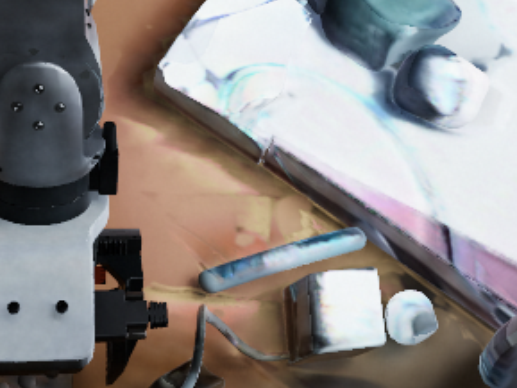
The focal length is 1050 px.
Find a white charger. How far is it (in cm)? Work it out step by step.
Position in the image: (340, 304)
Edges: (284, 321), (380, 309)
Size in pixels = √((380 - 284)² + (321 - 309)²) = 97 px
Actual size ≈ 5.6 cm
Depth = focal length · actual size / size in pixels = 1050 · 5.6 / 97 = 60.6 cm
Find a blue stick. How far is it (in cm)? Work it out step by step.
Position in the image: (321, 249)
Edges: (198, 284), (363, 234)
Size in pixels = √((363 - 198)² + (284 - 234)²) = 172 px
Actual size ≈ 10.7 cm
Depth = focal length · actual size / size in pixels = 1050 · 10.7 / 172 = 65.3 cm
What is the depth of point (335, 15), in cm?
68.3
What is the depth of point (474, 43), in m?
0.709
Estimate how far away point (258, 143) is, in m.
0.647
